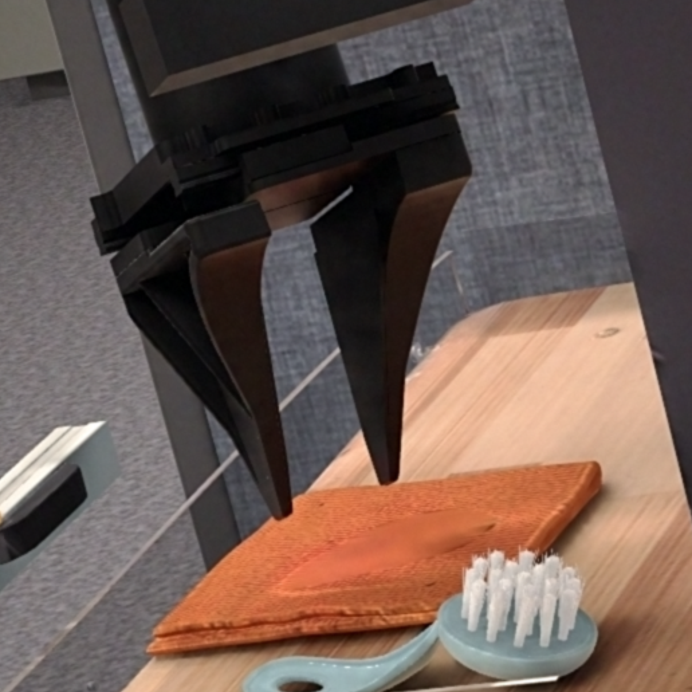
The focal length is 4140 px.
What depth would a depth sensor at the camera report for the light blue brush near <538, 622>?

approx. 1.080 m

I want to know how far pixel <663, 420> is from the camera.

approx. 1.259 m

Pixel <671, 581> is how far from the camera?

approx. 1.123 m

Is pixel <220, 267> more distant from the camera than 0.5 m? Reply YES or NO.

YES

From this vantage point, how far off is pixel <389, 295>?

approx. 1.137 m

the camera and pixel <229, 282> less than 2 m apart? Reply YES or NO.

YES

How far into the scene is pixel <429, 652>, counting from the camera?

approx. 1.083 m

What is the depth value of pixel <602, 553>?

approx. 1.159 m

